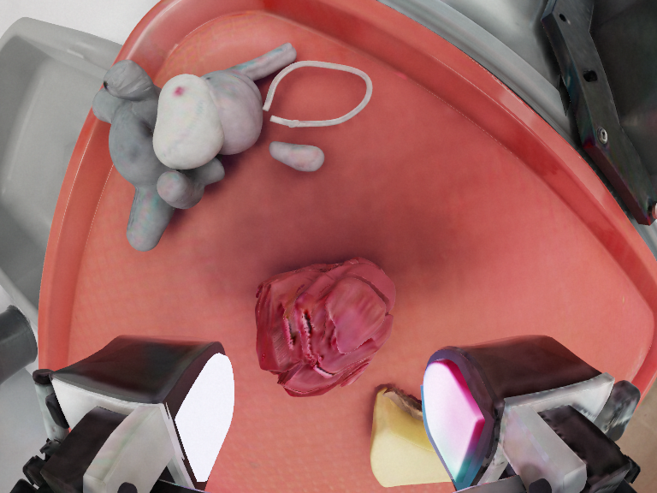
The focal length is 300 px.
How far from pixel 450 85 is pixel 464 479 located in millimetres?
124

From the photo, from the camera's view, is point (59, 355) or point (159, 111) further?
point (59, 355)

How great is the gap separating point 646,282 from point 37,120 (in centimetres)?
48.6

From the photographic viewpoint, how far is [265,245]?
0.387 ft

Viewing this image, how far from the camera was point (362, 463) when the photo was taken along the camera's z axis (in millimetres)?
139

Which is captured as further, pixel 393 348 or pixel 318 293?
pixel 393 348

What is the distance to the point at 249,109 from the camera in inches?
3.31

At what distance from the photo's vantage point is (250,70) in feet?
0.293

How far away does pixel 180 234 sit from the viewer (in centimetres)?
11.7

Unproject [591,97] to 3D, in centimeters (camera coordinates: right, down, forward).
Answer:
(11.2, -6.4, 8.3)

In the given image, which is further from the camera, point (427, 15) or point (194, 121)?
point (427, 15)

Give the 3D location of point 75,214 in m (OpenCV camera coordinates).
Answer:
(-0.117, -0.015, 0.105)

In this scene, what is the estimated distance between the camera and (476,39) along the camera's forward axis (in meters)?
0.094

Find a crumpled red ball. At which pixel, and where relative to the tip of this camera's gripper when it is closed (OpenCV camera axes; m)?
(319, 308), offset (-0.003, -0.014, 0.014)

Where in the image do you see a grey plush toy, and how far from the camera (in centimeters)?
[186,127], 7.0 centimeters

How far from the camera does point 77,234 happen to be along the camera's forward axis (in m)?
0.110

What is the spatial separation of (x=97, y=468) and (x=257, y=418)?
0.420ft

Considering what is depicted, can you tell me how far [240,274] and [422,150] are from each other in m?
0.089

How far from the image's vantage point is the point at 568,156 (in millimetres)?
98
